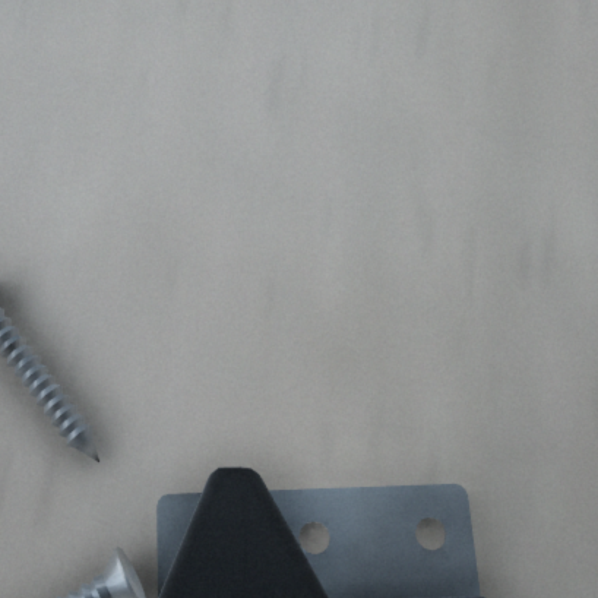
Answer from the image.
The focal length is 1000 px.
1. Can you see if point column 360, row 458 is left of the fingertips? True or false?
False
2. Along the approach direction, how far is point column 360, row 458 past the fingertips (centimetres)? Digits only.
1.7
